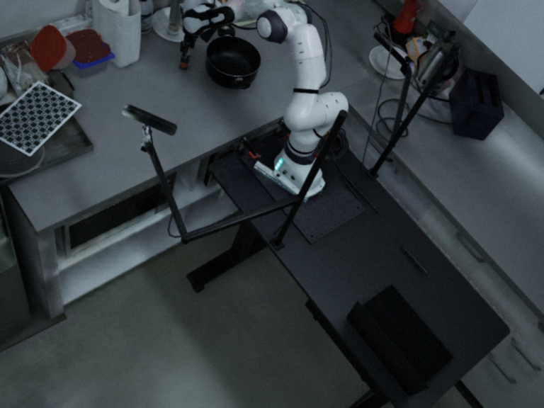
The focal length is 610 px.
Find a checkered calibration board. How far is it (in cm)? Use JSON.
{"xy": [25, 133], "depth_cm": 220.3}
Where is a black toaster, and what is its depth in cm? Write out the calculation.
Position in the image: (479, 93)
Edges: (471, 68), (480, 140)
Apparent span = sqrt((480 - 471)**2 + (140 - 68)**2) = 73 px
Physical span ~ 34.0 cm
Distance from the camera = focal length * physical span / apparent span = 610 * 34.0 / 73 = 284.1 cm
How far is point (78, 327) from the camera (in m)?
2.900
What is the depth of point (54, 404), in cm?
269.6
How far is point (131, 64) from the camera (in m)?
2.635
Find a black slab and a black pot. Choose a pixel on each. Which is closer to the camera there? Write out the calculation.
Black slab: at (394, 330), depth ~ 218.7 cm
Black pot: at (231, 52), depth ~ 279.3 cm
Depths: 218.7 < 279.3
Closer: black slab
